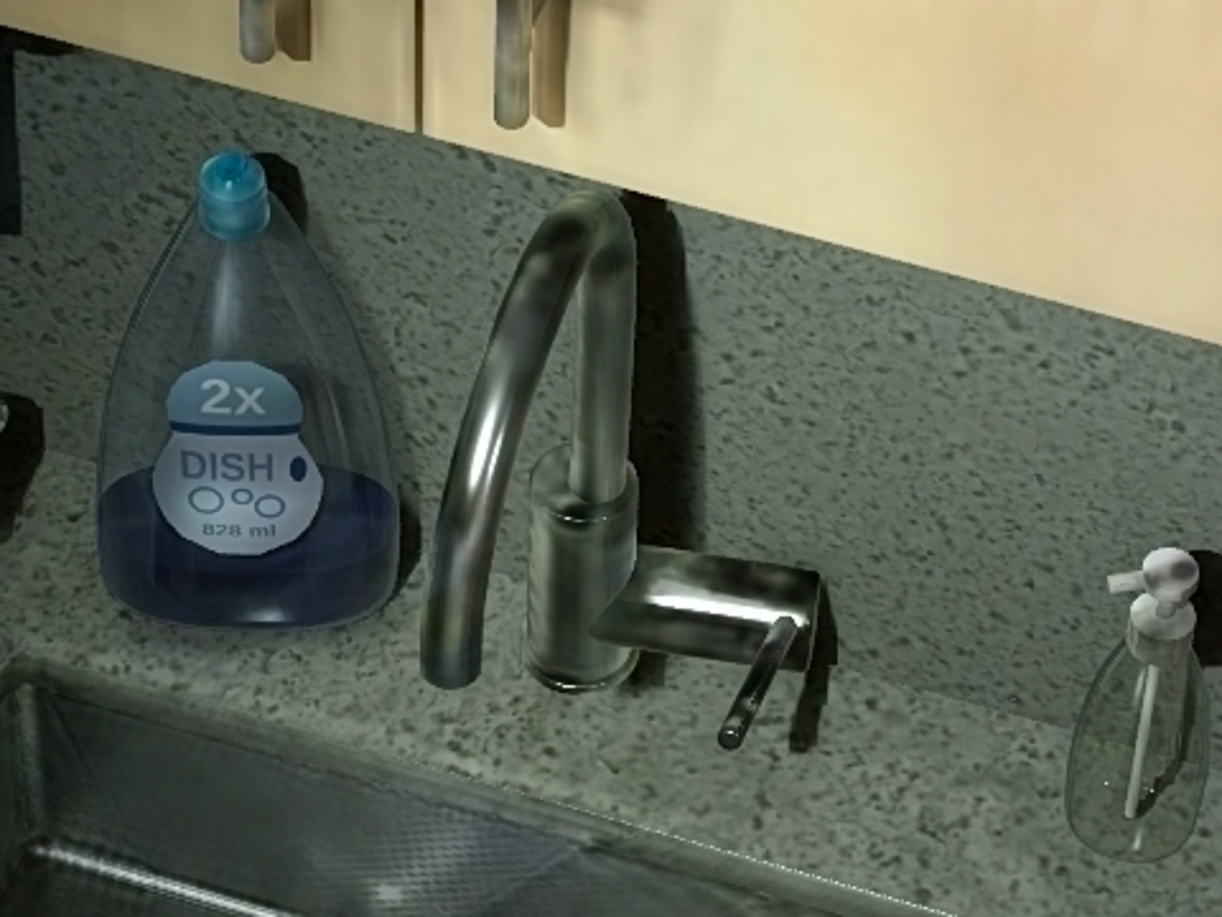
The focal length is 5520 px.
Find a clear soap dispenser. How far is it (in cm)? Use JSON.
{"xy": [1146, 747], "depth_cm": 237.5}
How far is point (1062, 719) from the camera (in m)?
2.49
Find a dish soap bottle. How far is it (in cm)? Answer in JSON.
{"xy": [238, 357], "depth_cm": 236.4}
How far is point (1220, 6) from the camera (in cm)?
174.8
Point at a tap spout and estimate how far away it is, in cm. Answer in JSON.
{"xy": [558, 253], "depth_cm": 218.3}
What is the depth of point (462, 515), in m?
2.15
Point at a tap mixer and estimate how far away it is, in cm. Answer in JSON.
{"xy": [775, 594], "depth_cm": 245.0}
